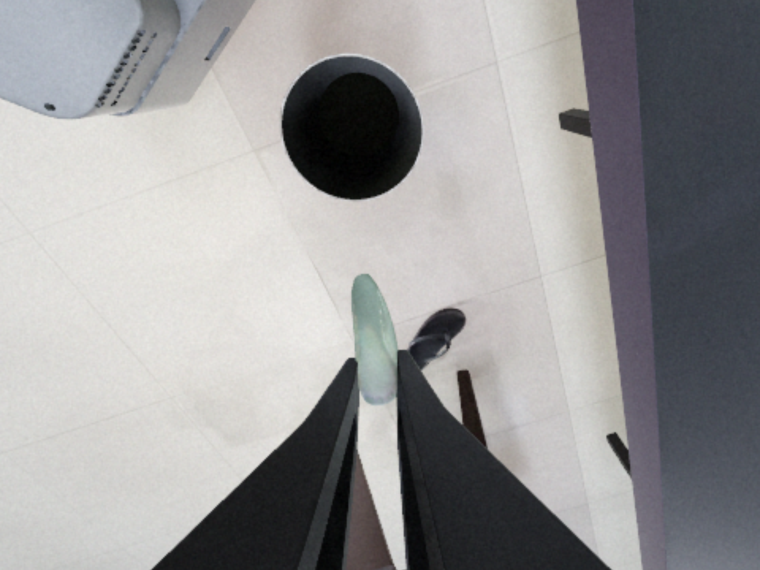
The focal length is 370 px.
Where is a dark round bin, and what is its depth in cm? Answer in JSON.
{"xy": [345, 124], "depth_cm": 87.4}
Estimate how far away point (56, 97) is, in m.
0.485
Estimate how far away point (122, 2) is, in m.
0.455
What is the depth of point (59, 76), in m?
0.473
